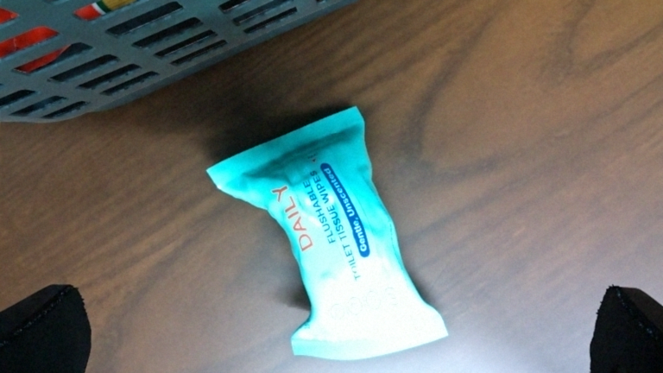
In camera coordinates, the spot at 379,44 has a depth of 32.5 cm.
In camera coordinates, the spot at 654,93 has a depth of 31.0 cm.
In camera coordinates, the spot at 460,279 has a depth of 31.4 cm.
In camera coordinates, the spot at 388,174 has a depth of 32.1 cm.
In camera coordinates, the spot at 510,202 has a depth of 31.4 cm.
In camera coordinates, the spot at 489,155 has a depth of 31.6 cm.
